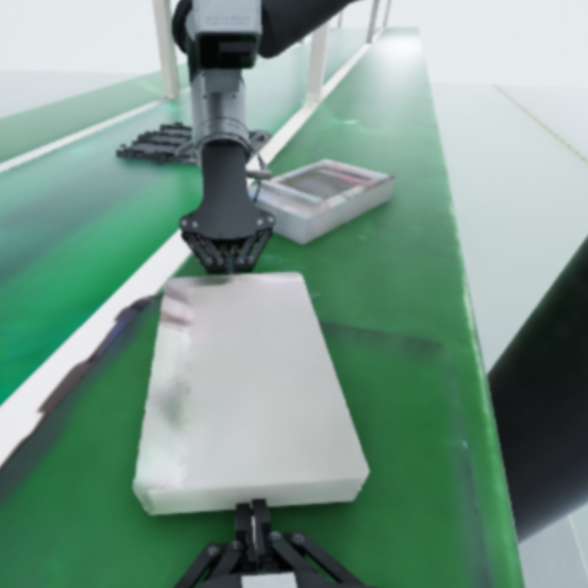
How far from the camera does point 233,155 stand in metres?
0.355

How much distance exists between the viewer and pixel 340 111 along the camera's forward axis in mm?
1047

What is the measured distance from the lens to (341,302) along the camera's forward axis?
35.9 cm

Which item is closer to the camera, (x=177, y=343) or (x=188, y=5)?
(x=177, y=343)

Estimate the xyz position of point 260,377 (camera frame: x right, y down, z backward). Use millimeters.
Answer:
(-27, 56, -214)

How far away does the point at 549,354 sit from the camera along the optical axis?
30.0cm

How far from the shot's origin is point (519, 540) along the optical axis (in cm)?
39.9

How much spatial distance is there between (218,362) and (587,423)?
0.901 feet

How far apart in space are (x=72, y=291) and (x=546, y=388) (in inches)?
17.01

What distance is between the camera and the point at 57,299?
0.320 metres

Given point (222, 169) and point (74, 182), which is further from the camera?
point (74, 182)

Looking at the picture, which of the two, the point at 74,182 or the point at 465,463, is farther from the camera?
the point at 74,182

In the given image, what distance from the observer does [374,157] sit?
0.741 metres

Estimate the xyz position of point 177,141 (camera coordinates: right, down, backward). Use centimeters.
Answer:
(-26.5, -30.2, -75.2)

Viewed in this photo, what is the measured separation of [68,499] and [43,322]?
0.604 feet

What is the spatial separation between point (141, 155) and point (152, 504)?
671 millimetres

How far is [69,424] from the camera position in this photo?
211 millimetres
